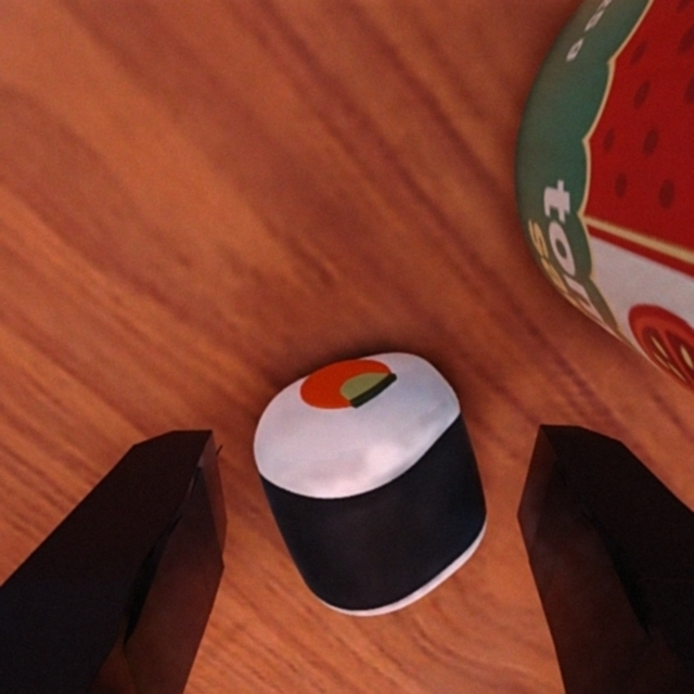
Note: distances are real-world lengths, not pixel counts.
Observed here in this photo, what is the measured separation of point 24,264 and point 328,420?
0.063 m

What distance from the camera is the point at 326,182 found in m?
0.093

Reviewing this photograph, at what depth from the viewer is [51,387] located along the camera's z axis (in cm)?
10.7

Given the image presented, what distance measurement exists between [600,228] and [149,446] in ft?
0.222

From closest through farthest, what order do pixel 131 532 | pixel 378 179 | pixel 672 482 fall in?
pixel 131 532
pixel 378 179
pixel 672 482

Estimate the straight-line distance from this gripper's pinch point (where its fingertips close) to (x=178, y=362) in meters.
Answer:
0.042

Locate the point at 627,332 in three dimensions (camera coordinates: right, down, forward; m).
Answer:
(0.035, -0.002, 0.069)

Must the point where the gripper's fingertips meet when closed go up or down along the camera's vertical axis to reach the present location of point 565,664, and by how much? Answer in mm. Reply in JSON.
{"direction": "down", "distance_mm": 22}

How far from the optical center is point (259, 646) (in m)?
0.131

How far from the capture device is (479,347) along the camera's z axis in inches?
4.10

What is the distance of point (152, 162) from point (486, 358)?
2.69 inches

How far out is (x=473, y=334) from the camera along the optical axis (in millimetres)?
103

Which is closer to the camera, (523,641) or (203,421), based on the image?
(203,421)

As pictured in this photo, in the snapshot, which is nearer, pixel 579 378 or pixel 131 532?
pixel 131 532

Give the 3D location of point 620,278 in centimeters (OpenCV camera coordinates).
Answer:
(3.0, -0.8, 6.1)

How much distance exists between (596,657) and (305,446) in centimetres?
4.4

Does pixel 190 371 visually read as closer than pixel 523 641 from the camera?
Yes

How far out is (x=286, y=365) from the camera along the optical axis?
105 millimetres

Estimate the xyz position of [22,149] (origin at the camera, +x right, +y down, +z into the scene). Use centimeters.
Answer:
(-5.3, -3.3, 9.1)

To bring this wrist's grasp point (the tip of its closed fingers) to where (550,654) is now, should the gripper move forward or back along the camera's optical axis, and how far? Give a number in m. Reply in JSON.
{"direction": "forward", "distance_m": 0.039}

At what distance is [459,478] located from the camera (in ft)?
0.276

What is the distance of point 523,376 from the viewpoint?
4.18 inches

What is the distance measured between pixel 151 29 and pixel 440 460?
0.258ft

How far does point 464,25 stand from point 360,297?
4.6 cm

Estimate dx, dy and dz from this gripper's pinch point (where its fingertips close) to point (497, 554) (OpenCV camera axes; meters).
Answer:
(0.028, 0.025, 0.028)

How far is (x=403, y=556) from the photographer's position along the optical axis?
0.081 metres

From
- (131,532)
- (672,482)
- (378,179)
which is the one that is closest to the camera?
(131,532)
